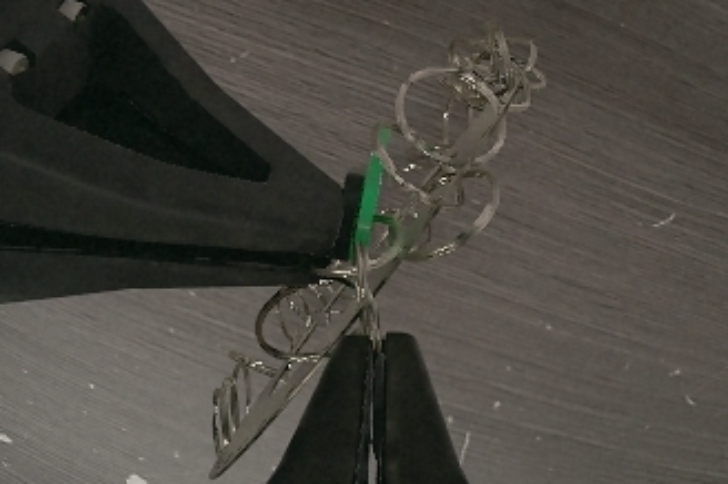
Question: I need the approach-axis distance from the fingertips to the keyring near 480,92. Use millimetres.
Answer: 61 millimetres ahead.

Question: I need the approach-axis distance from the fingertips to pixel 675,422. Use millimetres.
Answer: 91 millimetres ahead.

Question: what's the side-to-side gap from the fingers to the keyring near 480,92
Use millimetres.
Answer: 20 millimetres to the right, roughly.

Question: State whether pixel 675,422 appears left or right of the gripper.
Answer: right

